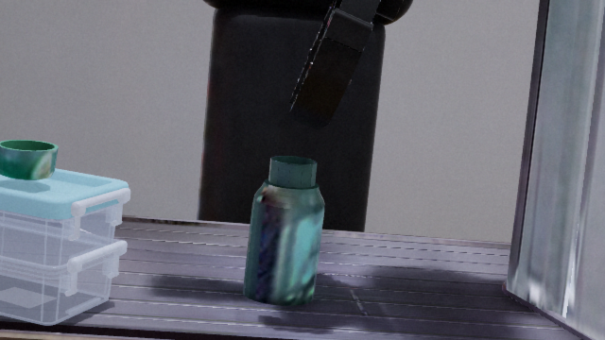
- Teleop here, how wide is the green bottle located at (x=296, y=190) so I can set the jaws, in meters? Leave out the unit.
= 0.053
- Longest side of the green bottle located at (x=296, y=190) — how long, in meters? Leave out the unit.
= 0.110
